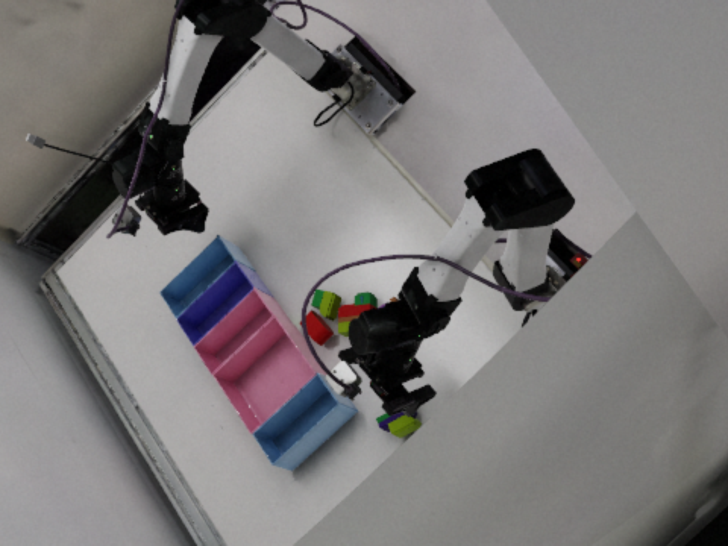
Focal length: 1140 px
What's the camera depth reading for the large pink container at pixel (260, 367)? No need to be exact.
about 216cm

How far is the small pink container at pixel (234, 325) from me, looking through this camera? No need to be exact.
about 218cm

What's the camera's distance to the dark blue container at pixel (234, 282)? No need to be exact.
about 222cm

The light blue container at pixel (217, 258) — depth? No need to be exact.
about 226cm

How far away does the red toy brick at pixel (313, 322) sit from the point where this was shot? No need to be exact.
about 209cm

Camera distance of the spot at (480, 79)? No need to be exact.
about 214cm

